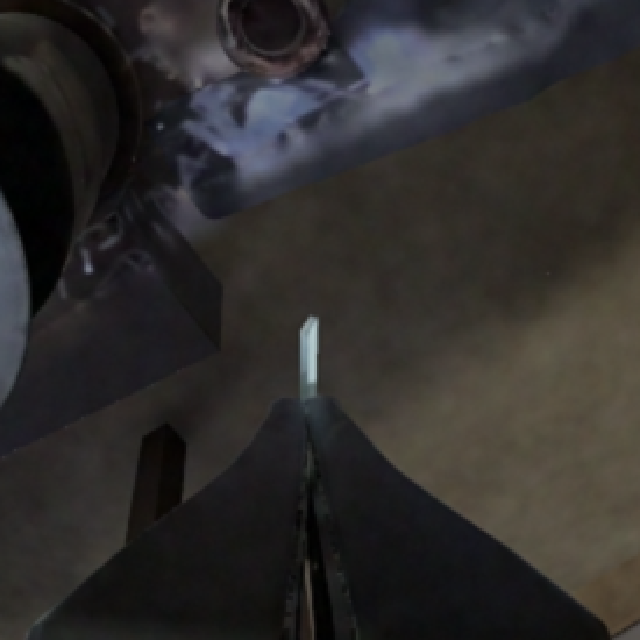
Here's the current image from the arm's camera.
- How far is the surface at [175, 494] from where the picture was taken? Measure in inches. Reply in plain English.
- The surface at [175, 494] appears at a camera distance of 35.3 in.
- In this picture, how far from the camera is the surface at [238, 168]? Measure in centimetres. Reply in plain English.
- Relative to the camera, the surface at [238, 168] sits at a depth of 80.7 cm.
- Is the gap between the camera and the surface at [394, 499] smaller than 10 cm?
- yep
